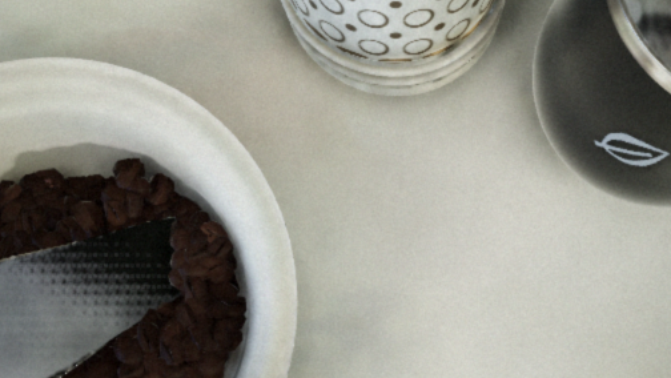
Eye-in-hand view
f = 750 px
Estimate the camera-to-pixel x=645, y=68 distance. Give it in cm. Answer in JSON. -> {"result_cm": 17.4}
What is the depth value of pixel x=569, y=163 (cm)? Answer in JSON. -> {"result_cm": 24.3}
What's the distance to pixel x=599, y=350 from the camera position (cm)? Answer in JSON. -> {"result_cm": 26.5}
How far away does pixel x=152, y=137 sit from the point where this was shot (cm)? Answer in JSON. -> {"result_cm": 25.3}
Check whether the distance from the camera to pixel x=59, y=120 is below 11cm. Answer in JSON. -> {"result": false}
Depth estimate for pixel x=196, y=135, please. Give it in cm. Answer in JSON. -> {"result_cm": 23.5}
